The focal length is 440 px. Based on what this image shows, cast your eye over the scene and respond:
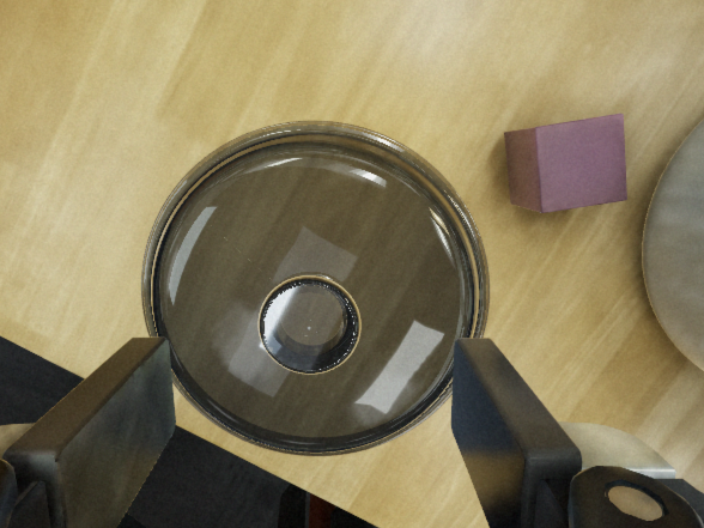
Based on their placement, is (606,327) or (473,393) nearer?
(473,393)

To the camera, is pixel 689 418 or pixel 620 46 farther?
pixel 689 418

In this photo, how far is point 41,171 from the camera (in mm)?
153

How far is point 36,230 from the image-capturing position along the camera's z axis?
0.517 feet

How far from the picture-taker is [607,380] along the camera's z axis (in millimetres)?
175

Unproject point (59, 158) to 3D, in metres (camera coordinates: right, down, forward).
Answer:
(-0.104, -0.038, 0.152)

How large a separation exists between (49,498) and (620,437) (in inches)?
2.97

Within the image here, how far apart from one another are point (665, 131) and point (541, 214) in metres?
0.049

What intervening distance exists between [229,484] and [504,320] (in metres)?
1.054

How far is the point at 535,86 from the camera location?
0.149 m

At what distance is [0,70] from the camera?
14.4cm

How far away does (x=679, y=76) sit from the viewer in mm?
149

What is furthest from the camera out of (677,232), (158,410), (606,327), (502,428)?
(606,327)

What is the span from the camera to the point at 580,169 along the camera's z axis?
0.130m

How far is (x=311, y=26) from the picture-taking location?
0.143 meters

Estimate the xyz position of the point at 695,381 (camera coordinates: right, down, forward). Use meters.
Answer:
(0.130, 0.044, 0.176)

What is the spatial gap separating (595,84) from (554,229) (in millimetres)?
51
